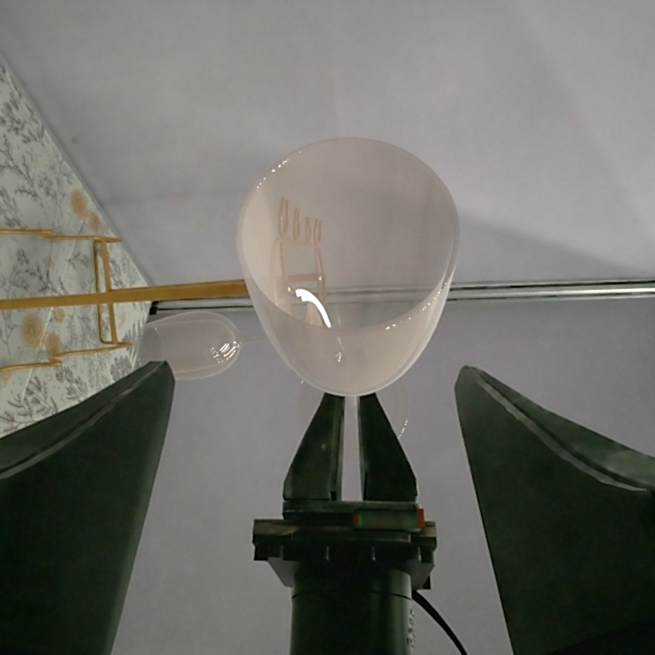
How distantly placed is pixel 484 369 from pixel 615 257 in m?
0.294

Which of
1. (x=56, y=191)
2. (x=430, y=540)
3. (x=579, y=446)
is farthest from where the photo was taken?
(x=56, y=191)

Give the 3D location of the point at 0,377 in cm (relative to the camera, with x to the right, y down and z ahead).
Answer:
(-35.4, 5.4, 55.6)

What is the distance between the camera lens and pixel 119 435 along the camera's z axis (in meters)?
0.117

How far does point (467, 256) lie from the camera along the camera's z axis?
0.886 m

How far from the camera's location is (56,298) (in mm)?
451

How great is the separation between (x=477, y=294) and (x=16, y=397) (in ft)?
2.382

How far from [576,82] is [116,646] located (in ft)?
3.116

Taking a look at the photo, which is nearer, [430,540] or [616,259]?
[430,540]

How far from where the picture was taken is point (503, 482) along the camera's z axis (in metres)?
0.118

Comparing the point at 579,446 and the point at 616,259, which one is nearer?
the point at 579,446

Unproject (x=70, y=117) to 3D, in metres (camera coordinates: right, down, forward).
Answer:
(-0.337, -0.275, 0.673)

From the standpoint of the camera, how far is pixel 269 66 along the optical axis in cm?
60.7

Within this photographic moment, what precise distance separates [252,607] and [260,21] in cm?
74.7

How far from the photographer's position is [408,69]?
1.985ft

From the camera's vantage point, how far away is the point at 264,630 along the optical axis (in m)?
0.705

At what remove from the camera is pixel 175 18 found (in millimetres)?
563
